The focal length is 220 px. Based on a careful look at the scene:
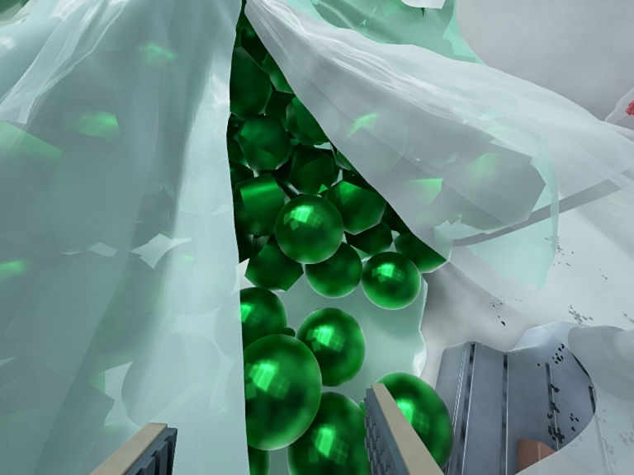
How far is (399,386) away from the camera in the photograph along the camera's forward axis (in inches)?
3.97

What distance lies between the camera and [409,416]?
0.091 metres

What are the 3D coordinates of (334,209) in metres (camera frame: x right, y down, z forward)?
(0.009, -0.015, 0.115)

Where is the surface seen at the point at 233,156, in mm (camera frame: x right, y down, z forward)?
(-68, -66, 178)

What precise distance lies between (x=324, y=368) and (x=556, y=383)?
13.1 cm

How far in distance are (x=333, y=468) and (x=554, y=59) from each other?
74.0 cm

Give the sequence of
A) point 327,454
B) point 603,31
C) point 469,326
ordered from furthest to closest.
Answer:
1. point 603,31
2. point 469,326
3. point 327,454

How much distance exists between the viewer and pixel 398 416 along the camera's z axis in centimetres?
5.9

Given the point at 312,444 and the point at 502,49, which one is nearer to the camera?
the point at 312,444

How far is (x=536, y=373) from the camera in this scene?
0.401 feet

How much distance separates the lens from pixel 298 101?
0.461 ft

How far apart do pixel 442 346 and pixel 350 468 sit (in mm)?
99

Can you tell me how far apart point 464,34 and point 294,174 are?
590 mm

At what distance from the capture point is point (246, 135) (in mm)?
141

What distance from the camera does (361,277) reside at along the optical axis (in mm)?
146

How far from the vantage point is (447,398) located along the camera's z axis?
117 mm

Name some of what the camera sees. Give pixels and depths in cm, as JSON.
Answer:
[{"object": "green bauble", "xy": [313, 234], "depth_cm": 10.5}]

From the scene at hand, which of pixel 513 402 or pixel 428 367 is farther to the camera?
pixel 428 367
